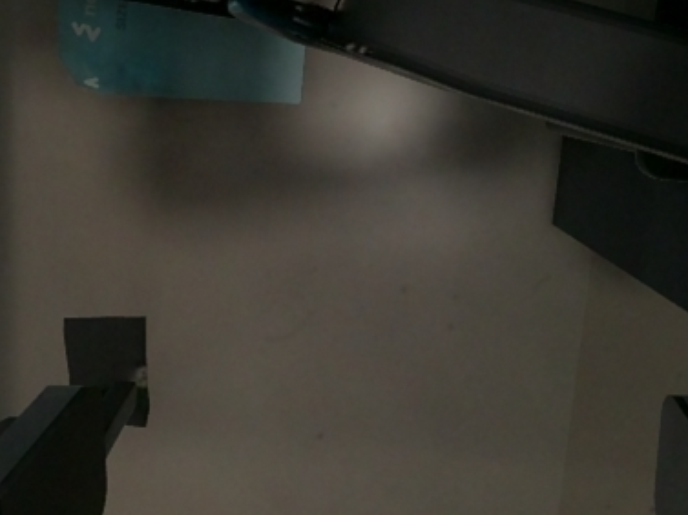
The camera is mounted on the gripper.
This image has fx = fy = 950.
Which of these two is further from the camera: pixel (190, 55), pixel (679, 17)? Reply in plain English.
Measured from the camera, the farther of pixel (190, 55) and pixel (679, 17) is pixel (190, 55).

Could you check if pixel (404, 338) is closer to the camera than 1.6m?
yes

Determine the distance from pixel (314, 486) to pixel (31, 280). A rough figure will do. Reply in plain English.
Pixel (31, 280) lies at a distance from pixel (314, 486) of about 0.4m.

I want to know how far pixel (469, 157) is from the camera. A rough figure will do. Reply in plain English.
The depth at pixel (469, 157) is 1.2m.

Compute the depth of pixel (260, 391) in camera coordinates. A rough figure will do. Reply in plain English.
The distance from the camera to pixel (260, 391) is 1.2m.

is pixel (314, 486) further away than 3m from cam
no

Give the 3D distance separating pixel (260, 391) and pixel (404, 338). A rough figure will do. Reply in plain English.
The estimated distance from pixel (404, 338) to pixel (260, 391) is 0.2m.

